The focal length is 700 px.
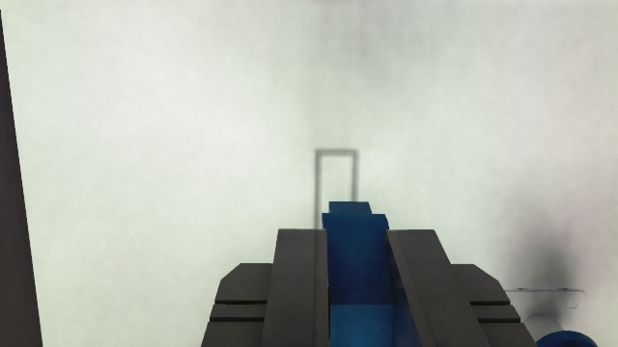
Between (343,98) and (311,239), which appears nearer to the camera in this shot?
(311,239)

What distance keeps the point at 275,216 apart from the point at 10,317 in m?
0.062

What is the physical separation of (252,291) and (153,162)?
51mm

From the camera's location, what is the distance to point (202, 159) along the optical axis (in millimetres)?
130

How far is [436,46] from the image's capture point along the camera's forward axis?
12.4 centimetres

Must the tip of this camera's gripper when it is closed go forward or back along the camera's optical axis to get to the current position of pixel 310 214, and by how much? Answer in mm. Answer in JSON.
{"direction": "forward", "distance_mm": 38}

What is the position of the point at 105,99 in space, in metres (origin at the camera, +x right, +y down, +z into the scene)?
(-0.037, -0.013, 0.126)

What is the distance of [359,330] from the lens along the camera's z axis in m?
0.089

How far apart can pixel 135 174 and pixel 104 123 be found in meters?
0.011

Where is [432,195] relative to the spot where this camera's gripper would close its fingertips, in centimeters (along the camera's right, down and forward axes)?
(1.7, -1.5, 3.7)

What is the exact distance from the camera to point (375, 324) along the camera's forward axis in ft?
0.292

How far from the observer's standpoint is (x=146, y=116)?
12.7cm

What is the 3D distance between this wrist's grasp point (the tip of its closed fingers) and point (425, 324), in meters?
0.025

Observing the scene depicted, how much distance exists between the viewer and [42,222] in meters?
0.133

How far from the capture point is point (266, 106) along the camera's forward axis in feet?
0.416

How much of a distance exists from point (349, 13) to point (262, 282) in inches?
2.15

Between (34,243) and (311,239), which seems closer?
(311,239)

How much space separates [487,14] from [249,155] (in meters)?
0.049

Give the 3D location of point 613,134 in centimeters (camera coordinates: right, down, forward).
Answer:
(5.6, -0.7, 12.9)

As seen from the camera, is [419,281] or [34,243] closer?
[419,281]

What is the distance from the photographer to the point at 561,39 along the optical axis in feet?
0.404

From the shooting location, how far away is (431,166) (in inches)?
5.14

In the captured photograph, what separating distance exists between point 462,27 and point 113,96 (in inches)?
2.49

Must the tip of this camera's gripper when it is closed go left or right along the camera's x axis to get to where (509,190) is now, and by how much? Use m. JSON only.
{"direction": "right", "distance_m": 0.031}

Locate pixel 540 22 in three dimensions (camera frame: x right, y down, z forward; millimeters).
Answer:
(40, -26, 122)
